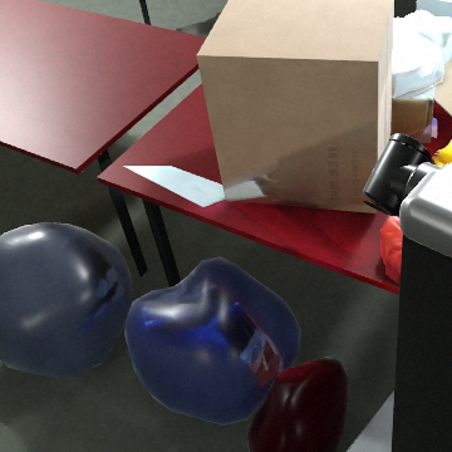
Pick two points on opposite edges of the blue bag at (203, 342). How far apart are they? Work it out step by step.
Physical size: about 52.9 cm
Opposite edges: (158, 401), (255, 278)
Size in pixels = sqrt((255 - 158)^2 + (401 - 278)^2) = 157 px
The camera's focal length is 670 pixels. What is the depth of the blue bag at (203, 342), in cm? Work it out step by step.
Distance from the camera = focal length * physical size / size in pixels = 670 * 52.9 / 157 = 225.8 cm
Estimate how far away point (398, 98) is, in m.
2.145
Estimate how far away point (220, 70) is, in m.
1.807
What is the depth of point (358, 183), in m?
1.965
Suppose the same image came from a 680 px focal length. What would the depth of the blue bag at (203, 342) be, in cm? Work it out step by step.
Distance from the camera = focal length * physical size / size in pixels = 680 * 52.9 / 157 = 229.1 cm
